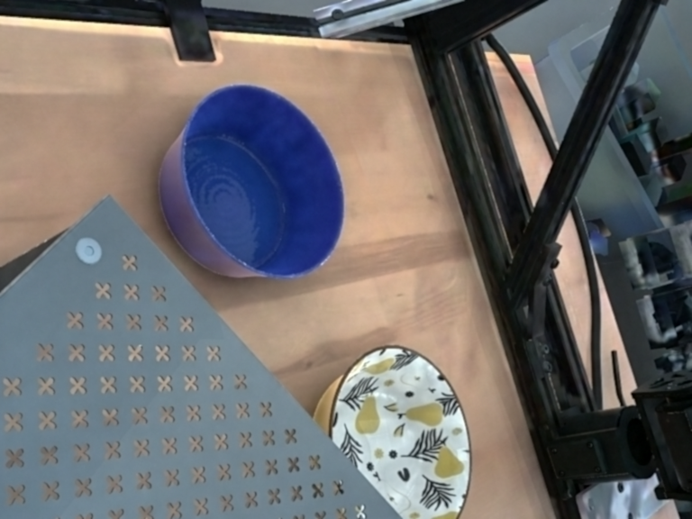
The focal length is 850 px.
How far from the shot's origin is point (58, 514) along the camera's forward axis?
272 millimetres

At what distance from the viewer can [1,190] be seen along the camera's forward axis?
0.43m

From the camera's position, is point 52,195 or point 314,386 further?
point 314,386

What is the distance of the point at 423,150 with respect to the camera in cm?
68.1

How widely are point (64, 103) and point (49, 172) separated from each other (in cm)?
4.4

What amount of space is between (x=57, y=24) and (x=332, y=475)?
30.0cm

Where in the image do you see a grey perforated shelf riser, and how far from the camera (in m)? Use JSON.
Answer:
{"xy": [107, 226], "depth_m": 0.311}

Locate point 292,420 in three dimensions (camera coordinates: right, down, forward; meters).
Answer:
(-0.022, 0.066, 0.346)

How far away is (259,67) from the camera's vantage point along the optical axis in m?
0.58

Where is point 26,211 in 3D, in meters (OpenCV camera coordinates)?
(-0.165, -0.025, 0.437)

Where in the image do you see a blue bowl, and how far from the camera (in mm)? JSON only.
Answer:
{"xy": [250, 216], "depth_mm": 534}

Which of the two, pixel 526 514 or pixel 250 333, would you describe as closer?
pixel 250 333

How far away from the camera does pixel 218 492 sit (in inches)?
12.37

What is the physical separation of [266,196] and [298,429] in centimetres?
23.2

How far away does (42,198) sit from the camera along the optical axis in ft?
1.46

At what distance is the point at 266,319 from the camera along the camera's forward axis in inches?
20.70

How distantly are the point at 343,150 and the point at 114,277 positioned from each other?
13.03 inches

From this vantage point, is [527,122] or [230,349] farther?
[527,122]

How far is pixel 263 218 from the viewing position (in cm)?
54.2
